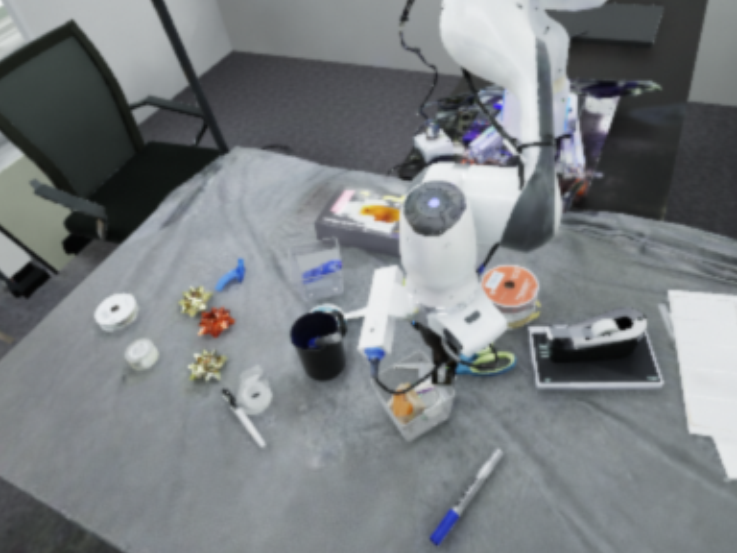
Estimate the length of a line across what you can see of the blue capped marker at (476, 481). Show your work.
Real span ≈ 11.5 cm
Edge pixels: (455, 512), (500, 449)
Span in the image = √((500 - 455)² + (512 - 449)²) = 77 px
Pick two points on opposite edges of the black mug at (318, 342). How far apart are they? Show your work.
Real span ≈ 12.0 cm
Edge pixels: (318, 311), (318, 381)
Span in the image = 381 - 311 = 70 px
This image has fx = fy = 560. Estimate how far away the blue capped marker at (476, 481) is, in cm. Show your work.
Distance from the camera = focal length · real span / span in the image = 560 · 11.5 / 77 = 83.6 cm
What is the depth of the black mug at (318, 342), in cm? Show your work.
Distance from the camera = focal length · real span / span in the image = 560 · 12.0 / 70 = 96.0 cm
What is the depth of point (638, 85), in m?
1.361
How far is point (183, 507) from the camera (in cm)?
85.7
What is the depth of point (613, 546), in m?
0.742
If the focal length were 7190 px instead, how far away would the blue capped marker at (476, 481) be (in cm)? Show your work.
Distance from the camera = focal length · real span / span in the image = 7190 · 11.5 / 77 = 1073.8 cm
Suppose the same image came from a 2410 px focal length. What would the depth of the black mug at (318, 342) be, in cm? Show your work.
Distance from the camera = focal length · real span / span in the image = 2410 · 12.0 / 70 = 413.1 cm
